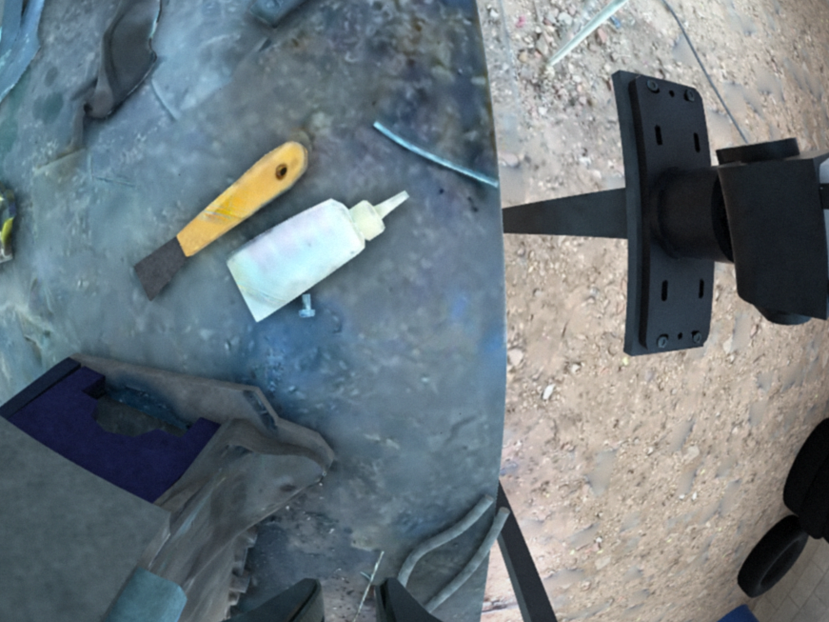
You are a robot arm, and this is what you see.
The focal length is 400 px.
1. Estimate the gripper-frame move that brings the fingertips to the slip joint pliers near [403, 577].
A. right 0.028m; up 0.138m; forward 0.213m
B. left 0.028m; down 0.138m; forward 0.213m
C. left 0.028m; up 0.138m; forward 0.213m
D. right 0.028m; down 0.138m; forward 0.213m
D
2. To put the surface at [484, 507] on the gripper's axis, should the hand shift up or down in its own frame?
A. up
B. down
B
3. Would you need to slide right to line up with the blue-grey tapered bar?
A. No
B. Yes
A
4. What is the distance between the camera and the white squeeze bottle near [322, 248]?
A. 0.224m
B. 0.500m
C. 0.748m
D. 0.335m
A
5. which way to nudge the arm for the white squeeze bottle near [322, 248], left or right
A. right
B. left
B
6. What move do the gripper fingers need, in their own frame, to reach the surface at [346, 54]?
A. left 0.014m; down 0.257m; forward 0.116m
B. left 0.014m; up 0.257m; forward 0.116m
B
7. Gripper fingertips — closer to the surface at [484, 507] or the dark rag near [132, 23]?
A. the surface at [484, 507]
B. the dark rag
A
